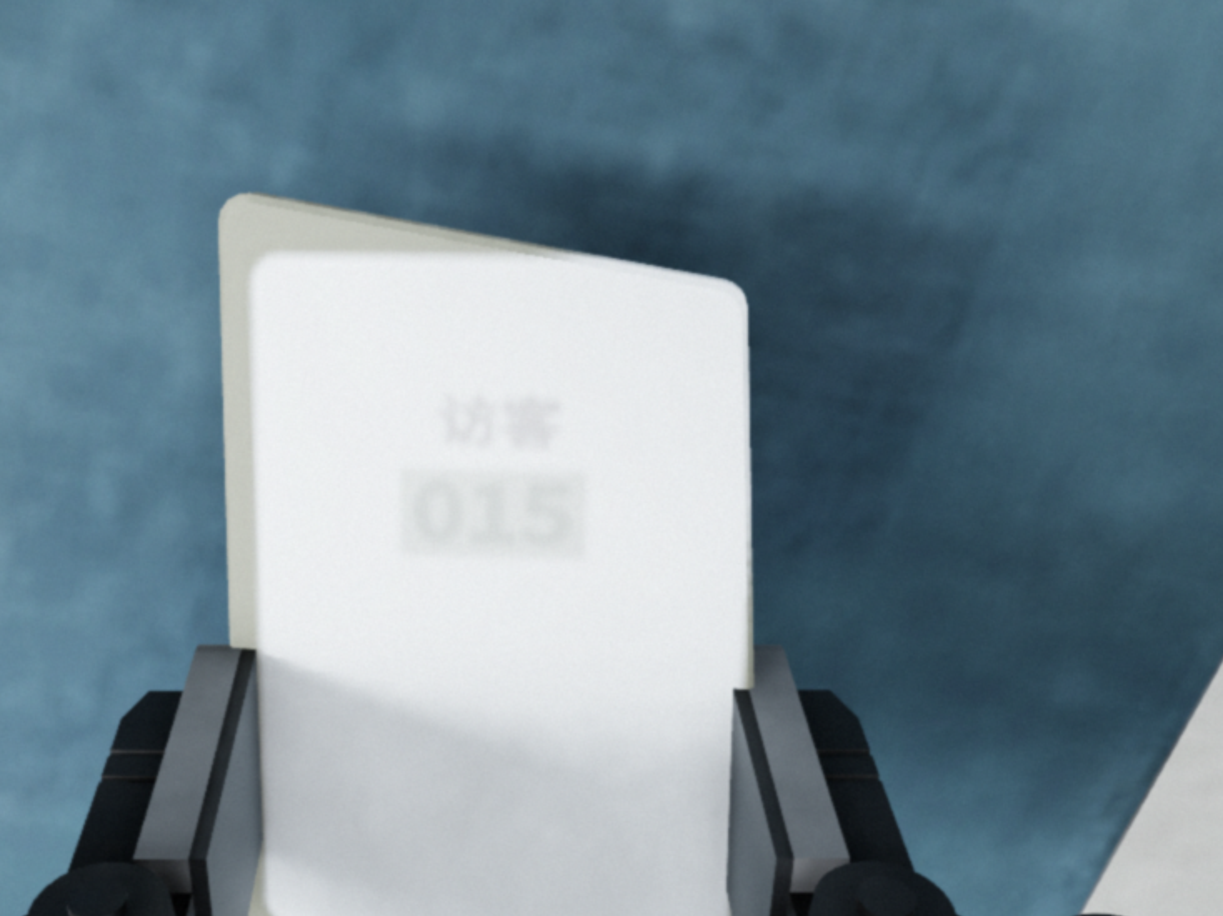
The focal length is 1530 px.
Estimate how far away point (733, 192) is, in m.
0.195
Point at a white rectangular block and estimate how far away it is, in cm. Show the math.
Location: (587, 493)
Edge pixels: (228, 593), (751, 585)
Size in the image = √((751 - 228)² + (593 - 585)²) = 523 px
True size ≈ 5.6 cm
Depth = focal length · true size / size in the image = 1530 · 5.6 / 523 = 16.4 cm
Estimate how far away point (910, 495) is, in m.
0.217
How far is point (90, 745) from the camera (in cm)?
23.7
